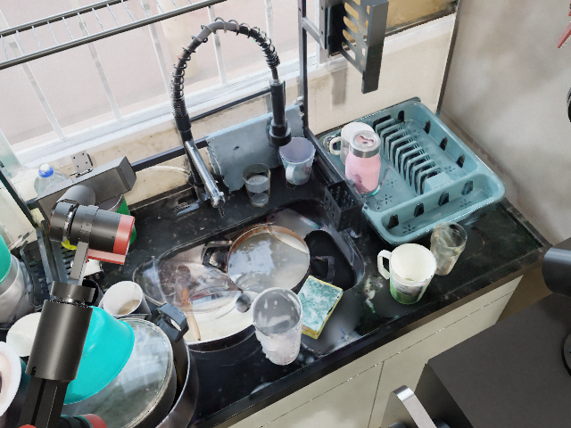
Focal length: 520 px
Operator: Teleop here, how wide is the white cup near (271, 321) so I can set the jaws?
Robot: approx. 8.3 centimetres
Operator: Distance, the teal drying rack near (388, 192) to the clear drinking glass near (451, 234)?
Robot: approx. 22.6 centimetres
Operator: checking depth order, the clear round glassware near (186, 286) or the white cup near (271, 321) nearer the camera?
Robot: the white cup
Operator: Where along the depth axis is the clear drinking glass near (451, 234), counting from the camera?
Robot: approx. 109.7 centimetres
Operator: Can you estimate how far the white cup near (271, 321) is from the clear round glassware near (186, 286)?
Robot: approx. 26.4 centimetres
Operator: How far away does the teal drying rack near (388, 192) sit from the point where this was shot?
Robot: approx. 127.7 centimetres
